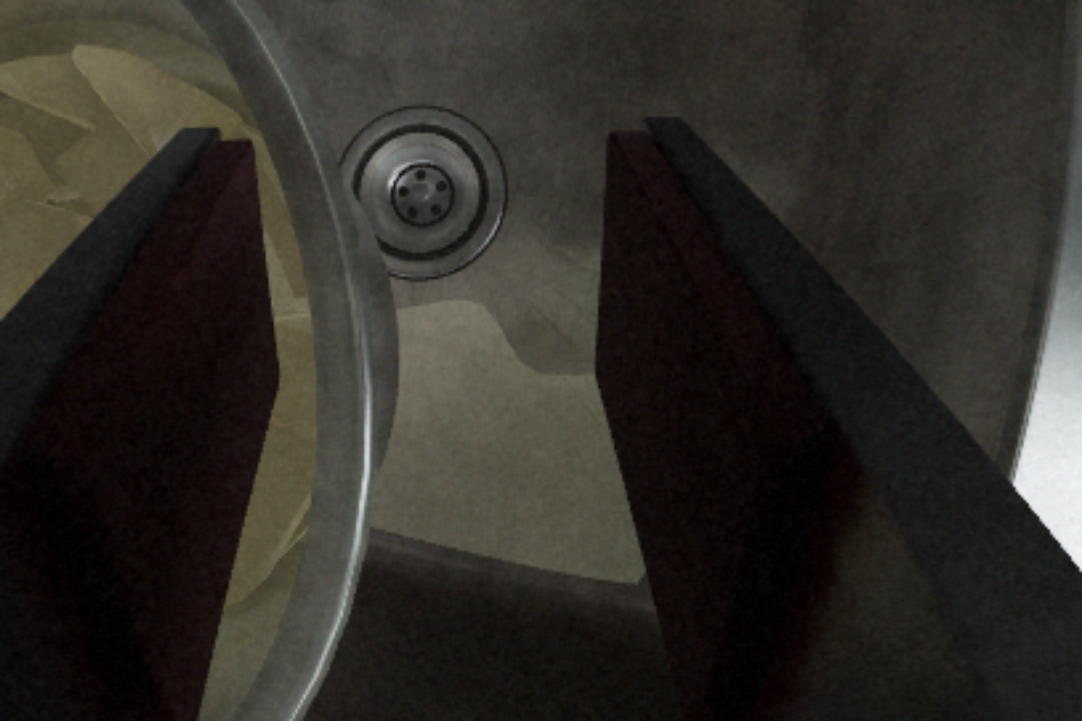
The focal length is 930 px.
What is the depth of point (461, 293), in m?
0.614
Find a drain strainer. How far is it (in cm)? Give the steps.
Location: (418, 211)
Edges: (358, 192), (480, 192)
Apparent size = 480 − 358 = 122 px
Real size ≈ 8.3 cm
Distance from the camera = focal length × real size / apparent size = 930 × 8.3 / 122 = 63.3 cm
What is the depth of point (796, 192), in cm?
58.7
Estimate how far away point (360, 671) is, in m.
0.427
